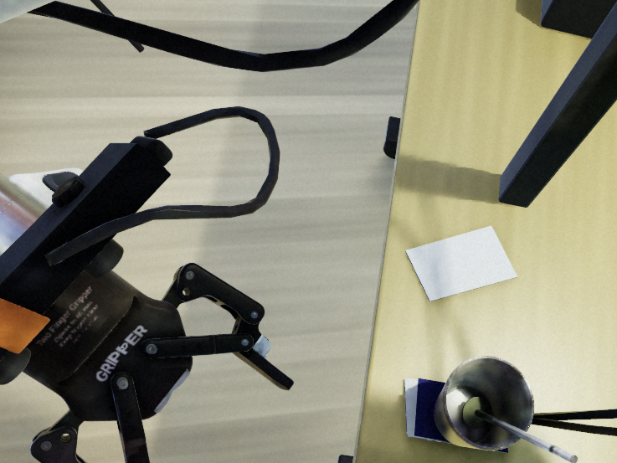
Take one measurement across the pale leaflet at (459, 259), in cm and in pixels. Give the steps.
Actual span ≈ 5.2 cm
Edges: (453, 236), (468, 290)
Span in pixels = √((468 − 453)² + (290 − 236)²) = 56 px
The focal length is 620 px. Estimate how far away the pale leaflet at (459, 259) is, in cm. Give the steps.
Depth = focal length × actual span ÷ span in pixels = 620 × 5.2 ÷ 56 = 57.6 cm
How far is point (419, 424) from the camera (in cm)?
49.4
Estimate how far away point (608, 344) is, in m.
0.550
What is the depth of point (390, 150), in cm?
150.9
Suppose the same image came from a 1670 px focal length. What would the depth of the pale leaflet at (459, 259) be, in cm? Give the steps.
Depth = focal length × actual span ÷ span in pixels = 1670 × 5.2 ÷ 56 = 155.1 cm
